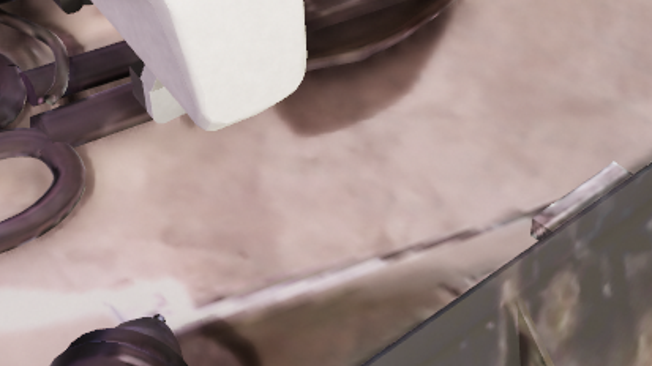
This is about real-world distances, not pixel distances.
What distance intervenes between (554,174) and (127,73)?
0.151 meters

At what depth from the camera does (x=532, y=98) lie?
1351 mm

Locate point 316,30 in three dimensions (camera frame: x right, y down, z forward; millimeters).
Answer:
(-3, -53, 1360)

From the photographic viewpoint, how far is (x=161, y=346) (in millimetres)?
1172

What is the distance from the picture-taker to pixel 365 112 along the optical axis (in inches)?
52.79

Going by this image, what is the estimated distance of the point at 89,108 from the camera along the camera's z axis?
1315 millimetres

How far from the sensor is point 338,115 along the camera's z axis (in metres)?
1.339

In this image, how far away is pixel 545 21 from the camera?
1.383 meters

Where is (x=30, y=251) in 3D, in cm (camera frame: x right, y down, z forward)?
(-9.7, 2.2, 128.1)

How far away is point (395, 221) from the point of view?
1301 mm

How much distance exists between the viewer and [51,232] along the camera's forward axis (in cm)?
128.8

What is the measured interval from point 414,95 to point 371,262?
8.7 centimetres

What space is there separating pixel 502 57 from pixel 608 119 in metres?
0.047

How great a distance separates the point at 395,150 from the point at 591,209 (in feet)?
0.627

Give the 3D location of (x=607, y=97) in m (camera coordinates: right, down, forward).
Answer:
(0.098, -0.030, 1.354)

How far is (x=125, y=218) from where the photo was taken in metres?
1.295
